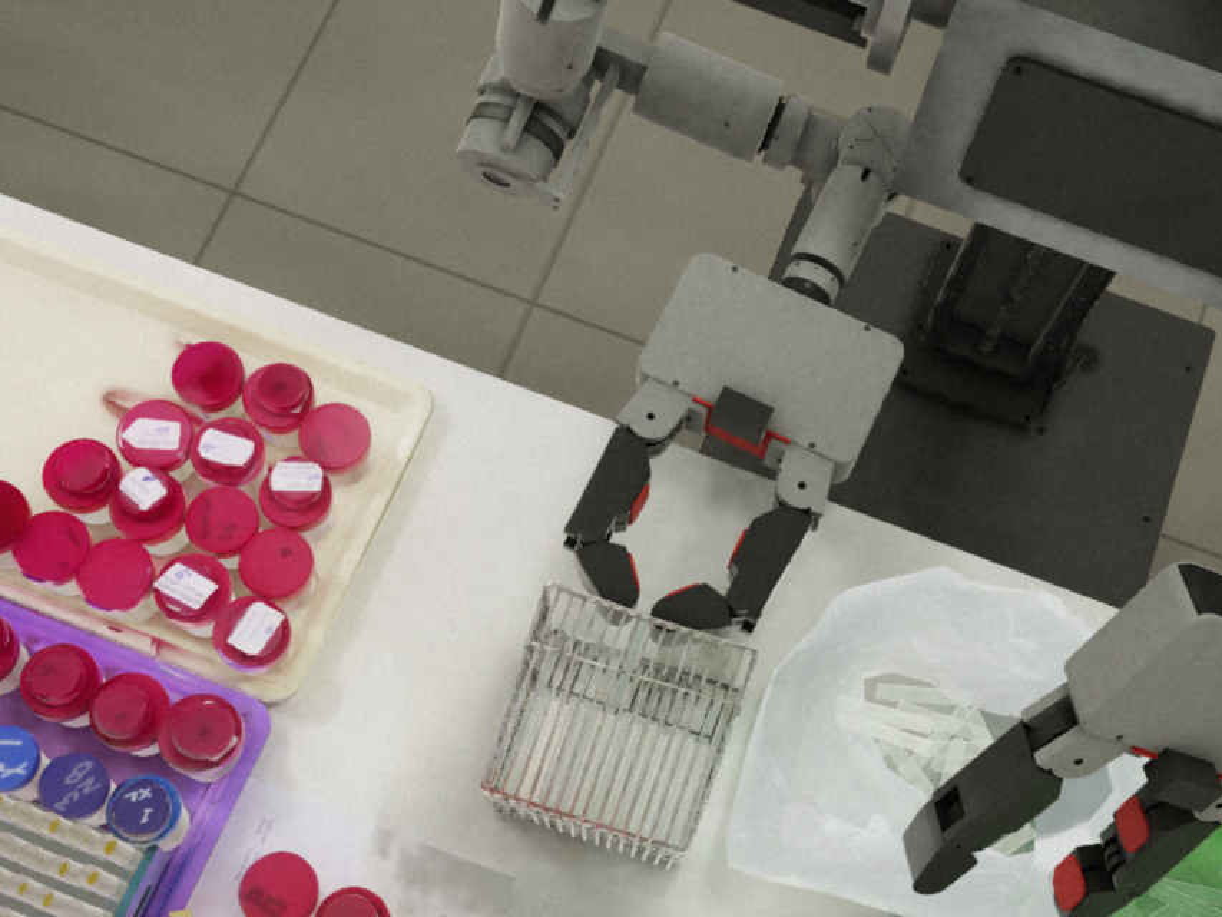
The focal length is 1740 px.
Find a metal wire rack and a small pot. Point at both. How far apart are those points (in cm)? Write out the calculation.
Metal wire rack: pixel (510, 724), depth: about 116.7 cm
Small pot: pixel (292, 473), depth: about 128.6 cm
Difference across the image: about 24.3 cm
Depth difference = 128.6 - 116.7 = 11.9 cm
Straight-line distance = sqrt(difference across the image^2 + depth difference^2) = sqrt(24.3^2 + 11.9^2) = 27.1 cm
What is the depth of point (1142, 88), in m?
1.014
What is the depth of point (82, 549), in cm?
126.9
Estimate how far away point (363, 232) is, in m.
2.441
